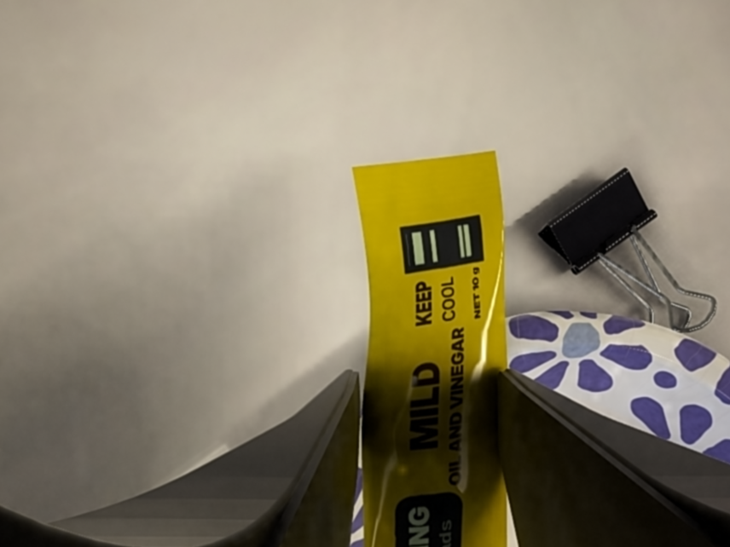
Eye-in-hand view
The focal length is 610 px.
> Give the 3D distance separating the yellow packet seen at column 430, row 231 and pixel column 570, row 530. Measure in centimetres.
6 cm
> Answer this for the image: pixel column 729, row 400 closer to the camera than the black binder clip seen at column 589, row 223?
yep
> What is the distance between the camera and the yellow packet seen at column 430, row 231 in centimetres?
12 cm
> Looking at this photo, would you say pixel column 551, row 365 is nearer to the camera than pixel column 570, row 530?
nope
> So how far is pixel column 551, row 365 from the black binder clip seen at column 589, row 223 in centimetres?
5 cm
> How far does the camera sit from pixel column 331, row 403 in centimetres?
9 cm
> Please report the distance between the lens and pixel column 477, row 321. Measure in centimetres.
12 cm
